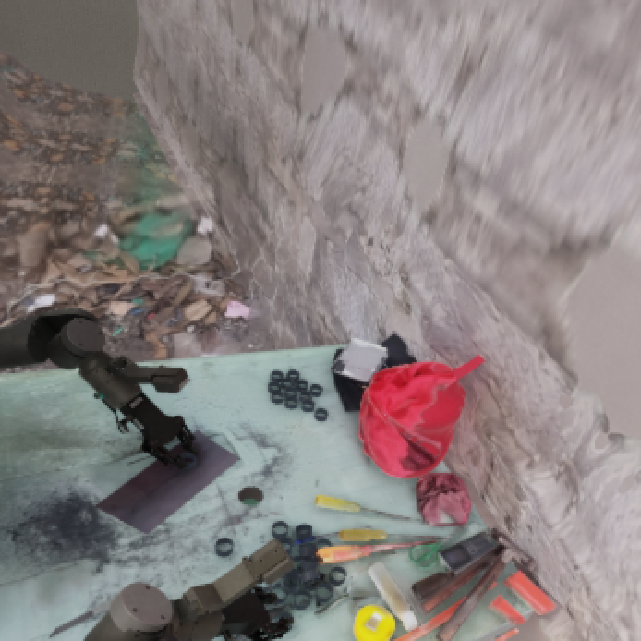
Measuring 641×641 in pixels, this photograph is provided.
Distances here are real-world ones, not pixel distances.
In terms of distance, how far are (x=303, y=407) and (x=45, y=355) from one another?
47.6cm

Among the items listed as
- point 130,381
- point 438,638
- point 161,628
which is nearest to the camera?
point 161,628

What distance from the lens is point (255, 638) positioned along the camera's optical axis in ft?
2.46

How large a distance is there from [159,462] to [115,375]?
183 mm

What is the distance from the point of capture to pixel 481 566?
0.94m

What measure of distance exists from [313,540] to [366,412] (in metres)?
0.28

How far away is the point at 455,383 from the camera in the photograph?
1.01 m

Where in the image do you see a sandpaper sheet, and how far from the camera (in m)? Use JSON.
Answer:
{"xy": [165, 492], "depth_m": 1.049}

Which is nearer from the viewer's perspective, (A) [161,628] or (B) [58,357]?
(A) [161,628]

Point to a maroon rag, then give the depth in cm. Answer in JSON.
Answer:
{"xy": [438, 507], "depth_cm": 104.5}

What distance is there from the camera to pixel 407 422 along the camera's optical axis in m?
1.01

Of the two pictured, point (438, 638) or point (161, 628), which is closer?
point (161, 628)

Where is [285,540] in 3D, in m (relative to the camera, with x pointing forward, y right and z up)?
(0.965, -0.061, -0.392)

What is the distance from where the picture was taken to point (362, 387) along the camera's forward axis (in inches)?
49.38

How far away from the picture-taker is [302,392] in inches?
51.84

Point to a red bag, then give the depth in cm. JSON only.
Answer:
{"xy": [420, 403], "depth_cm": 101.8}

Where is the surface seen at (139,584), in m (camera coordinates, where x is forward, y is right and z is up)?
(0.639, -0.196, -0.298)

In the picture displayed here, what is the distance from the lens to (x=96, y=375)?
103.7cm

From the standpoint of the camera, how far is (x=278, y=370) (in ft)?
4.48

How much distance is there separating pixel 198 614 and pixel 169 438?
452 mm
